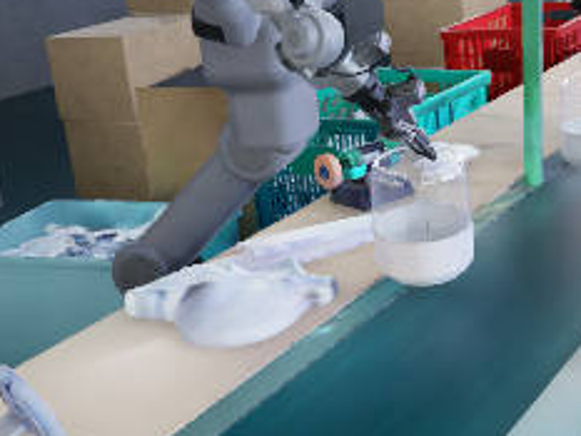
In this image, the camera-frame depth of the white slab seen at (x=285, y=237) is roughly two hundred one centimetres.
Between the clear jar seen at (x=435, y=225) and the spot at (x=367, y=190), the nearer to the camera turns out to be the clear jar seen at (x=435, y=225).
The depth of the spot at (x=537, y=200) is two hundred thirteen centimetres.
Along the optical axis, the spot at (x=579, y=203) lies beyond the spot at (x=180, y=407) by sixty-four centimetres.
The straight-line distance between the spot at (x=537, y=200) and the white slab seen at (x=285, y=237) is fifty-four centimetres.
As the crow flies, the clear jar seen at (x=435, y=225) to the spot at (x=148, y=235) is ninety-seven centimetres.
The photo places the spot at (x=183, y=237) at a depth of two hundred thirty-nine centimetres.
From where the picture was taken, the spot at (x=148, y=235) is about two hundred forty-three centimetres away.
